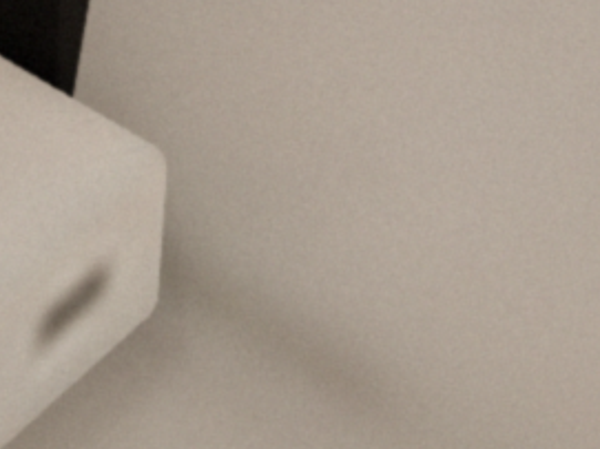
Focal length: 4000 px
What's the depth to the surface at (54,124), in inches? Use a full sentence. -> The picture puts the surface at (54,124) at a depth of 16.4in.
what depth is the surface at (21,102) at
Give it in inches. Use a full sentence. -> The z-distance from the camera to the surface at (21,102) is 16.5in.
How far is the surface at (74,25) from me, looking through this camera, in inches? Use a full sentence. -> The camera sees the surface at (74,25) at a depth of 16.5in.
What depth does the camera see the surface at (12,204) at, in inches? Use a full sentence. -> The surface at (12,204) is at a depth of 16.1in.
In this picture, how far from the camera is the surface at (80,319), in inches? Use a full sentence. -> The camera sees the surface at (80,319) at a depth of 16.3in.
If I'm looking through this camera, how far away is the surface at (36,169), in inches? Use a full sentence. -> Seen from the camera, the surface at (36,169) lies at a depth of 16.2in.
